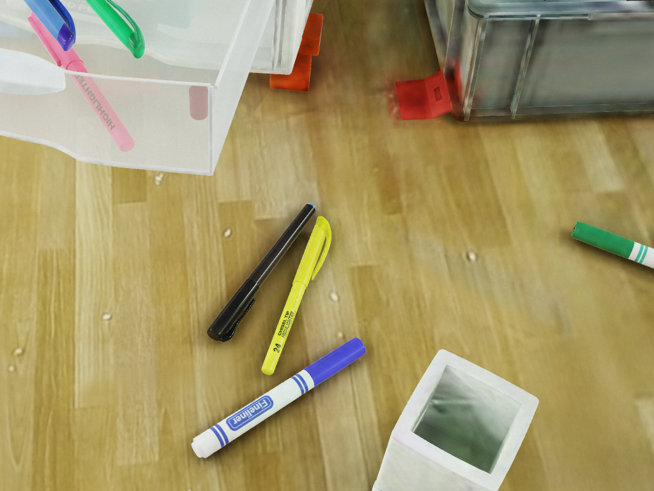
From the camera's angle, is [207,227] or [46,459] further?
[207,227]

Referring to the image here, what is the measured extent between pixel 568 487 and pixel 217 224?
31.8cm

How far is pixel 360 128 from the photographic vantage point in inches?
32.19

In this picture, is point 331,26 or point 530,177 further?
point 331,26

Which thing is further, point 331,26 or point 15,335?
point 331,26

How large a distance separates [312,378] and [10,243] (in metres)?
0.250

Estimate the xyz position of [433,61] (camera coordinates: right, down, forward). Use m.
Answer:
(0.095, -0.164, 0.870)

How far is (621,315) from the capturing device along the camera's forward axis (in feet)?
2.405

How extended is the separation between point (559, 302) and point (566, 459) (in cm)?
12.6

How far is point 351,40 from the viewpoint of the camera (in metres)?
0.876

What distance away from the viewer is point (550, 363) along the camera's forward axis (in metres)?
0.704

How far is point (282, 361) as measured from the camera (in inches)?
27.04

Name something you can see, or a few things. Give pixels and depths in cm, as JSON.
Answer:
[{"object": "white container", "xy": [430, 446], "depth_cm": 55.7}, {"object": "red tape", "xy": [417, 106], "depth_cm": 83.7}]

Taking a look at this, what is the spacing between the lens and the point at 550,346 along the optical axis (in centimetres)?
71.3

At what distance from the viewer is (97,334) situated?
687 mm

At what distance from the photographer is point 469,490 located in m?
0.556

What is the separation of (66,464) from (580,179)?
460 mm

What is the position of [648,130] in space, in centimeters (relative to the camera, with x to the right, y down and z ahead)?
(27.8, -9.9, 84.4)
